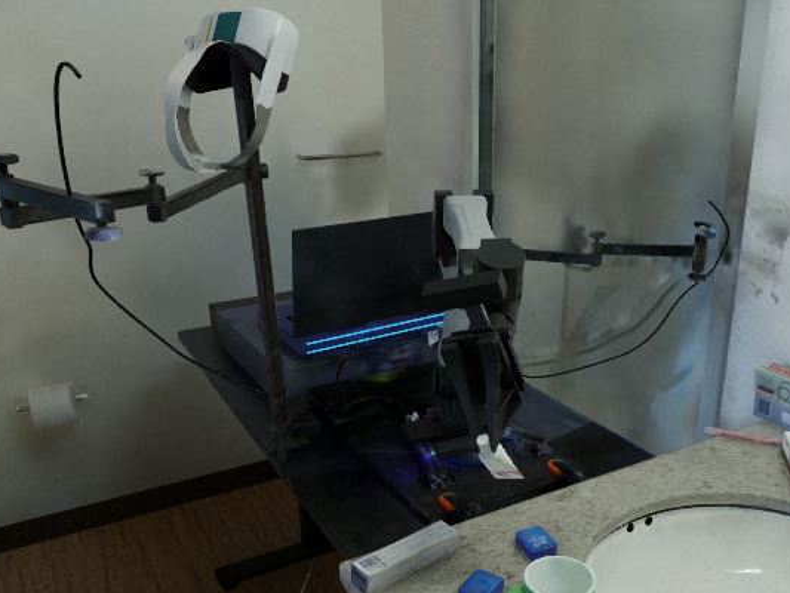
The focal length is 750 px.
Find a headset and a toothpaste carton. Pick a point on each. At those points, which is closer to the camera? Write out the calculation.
Headset: at (269, 49), depth ~ 114.9 cm
Toothpaste carton: at (436, 544), depth ~ 96.1 cm
Compare the depths: 96.1 < 114.9
Answer: toothpaste carton
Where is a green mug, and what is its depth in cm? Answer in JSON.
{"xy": [559, 589], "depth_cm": 84.5}
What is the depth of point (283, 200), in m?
2.560
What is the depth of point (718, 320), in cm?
150.7
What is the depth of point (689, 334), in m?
1.662
